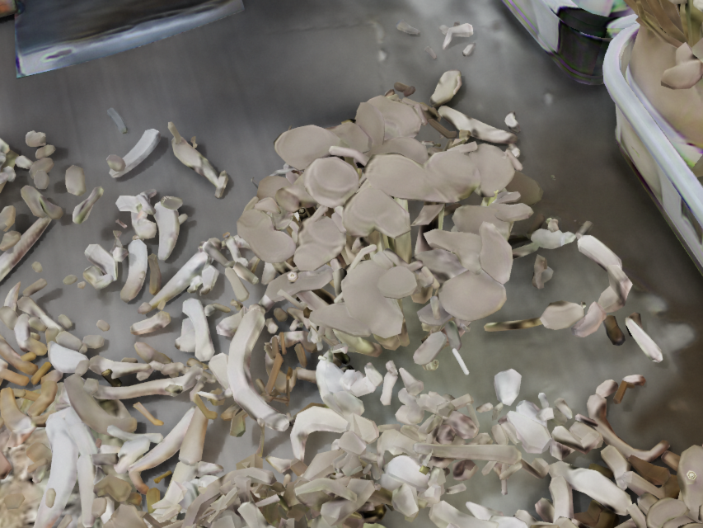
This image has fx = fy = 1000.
(1) Estimate, in the real 3D scene, the distance from the spot at (536, 345) to the spot at (135, 138).
Solution: 0.344m
(2) How far is the spot at (411, 190) away from the spot at (19, 226)?
Solution: 0.323m
(3) Depth to the spot at (135, 138), please.
Solution: 0.776m
